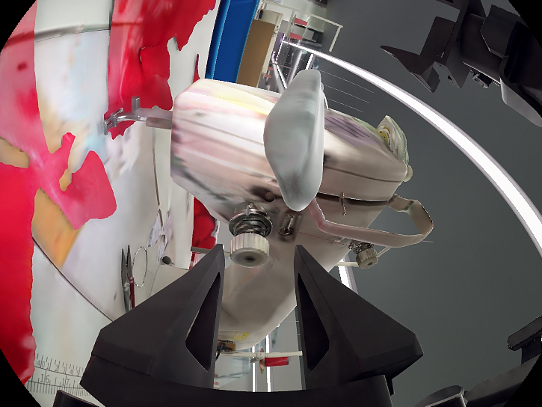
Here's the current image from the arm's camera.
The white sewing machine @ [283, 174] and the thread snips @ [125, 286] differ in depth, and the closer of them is the white sewing machine.
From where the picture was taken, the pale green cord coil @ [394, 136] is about 0.124 m away.
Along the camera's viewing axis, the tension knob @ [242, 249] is 0.104 m out.
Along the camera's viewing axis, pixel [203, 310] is 0.087 m out.
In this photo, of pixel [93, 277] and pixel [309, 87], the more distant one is pixel [93, 277].
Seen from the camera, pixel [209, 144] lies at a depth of 0.111 m.
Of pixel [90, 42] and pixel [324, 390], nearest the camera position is pixel [324, 390].
